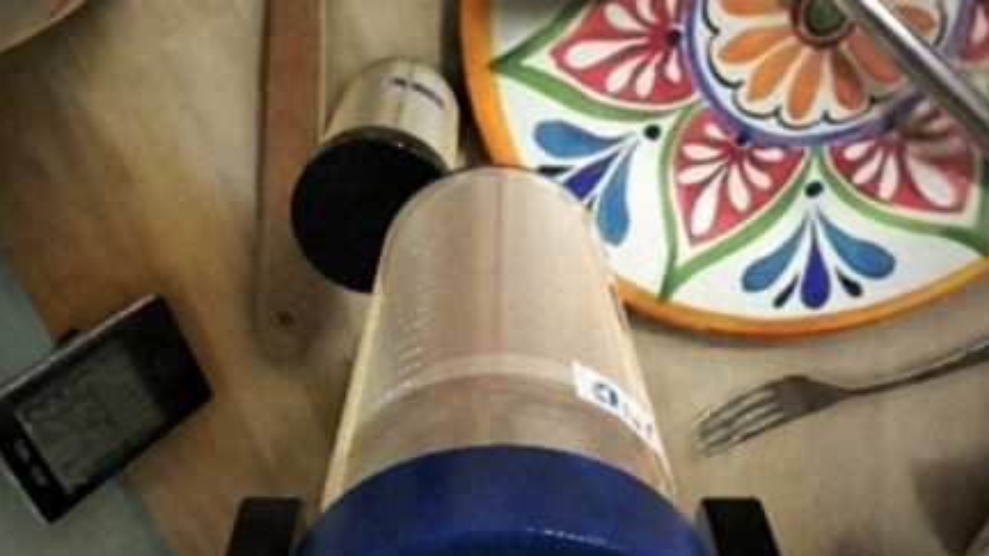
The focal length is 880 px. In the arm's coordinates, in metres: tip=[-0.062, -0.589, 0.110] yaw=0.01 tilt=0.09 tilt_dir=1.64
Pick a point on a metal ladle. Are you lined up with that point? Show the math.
Metal ladle: at (980, 129)
Spot straight below the gripper: (496, 470)
Gap right in the picture ≈ 0.184 m
Gap up in the picture ≈ -0.023 m (as if seen from straight overhead; perspective puts the point's pixel above the landing spot)
Picture right, in the arm's axes = (cos(yaw), sin(yaw)) = (cos(0.01), sin(0.01)) = (1.000, 0.010)
Picture up, in the arm's axes = (-sin(yaw), cos(yaw)) = (-0.010, 1.000)
Move = gap right · picture right + gap up · picture up = 0.184 · (1.000, 0.010) + (-0.023) · (-0.010, 1.000) = (0.184, -0.021) m
New position = tip + move = (-0.062, -0.589) + (0.184, -0.021) = (0.122, -0.610) m
Length of the move = √(0.184² + (-0.021)²) = 0.185 m
Lined up (within 0.02 m)? 0.185 ≥ 0.02, so no
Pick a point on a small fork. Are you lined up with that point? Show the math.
Small fork: at (804, 390)
Spot straight below the gripper: (496, 470)
Gap right in the picture ≈ 0.152 m
Gap up in the picture ≈ -0.157 m (as if seen from straight overhead; perspective puts the point's pixel above the landing spot)
Picture right, in the arm's axes = (cos(yaw), sin(yaw)) = (cos(0.01), sin(0.01)) = (1.000, 0.010)
Picture up, in the arm's axes = (-sin(yaw), cos(yaw)) = (-0.010, 1.000)
Move = gap right · picture right + gap up · picture up = 0.152 · (1.000, 0.010) + (-0.157) · (-0.010, 1.000) = (0.154, -0.155) m
New position = tip + move = (-0.062, -0.589) + (0.154, -0.155) = (0.092, -0.744) m
Length of the move = √(0.154² + (-0.155)²) = 0.218 m
Lined up (within 0.02 m)? 0.218 ≥ 0.02, so no
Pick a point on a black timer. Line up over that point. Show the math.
Black timer: at (106, 385)
Spot straight below the gripper: (496, 470)
Gap right in the picture ≈ -0.157 m
Gap up in the picture ≈ -0.128 m (as if seen from straight overhead; perspective puts the point's pixel above the landing spot)
Picture right, in the arm's axes = (cos(yaw), sin(yaw)) = (cos(0.01), sin(0.01)) = (1.000, 0.010)
Picture up, in the arm's axes = (-sin(yaw), cos(yaw)) = (-0.010, 1.000)
Move = gap right · picture right + gap up · picture up = -0.157 · (1.000, 0.010) + (-0.128) · (-0.010, 1.000) = (-0.156, -0.130) m
New position = tip + move = (-0.062, -0.589) + (-0.156, -0.130) = (-0.218, -0.719) m
Length of the move = √((-0.156)² + (-0.130)²) = 0.203 m
Lined up already (within 0.02 m)? 0.203 ≥ 0.02, so no
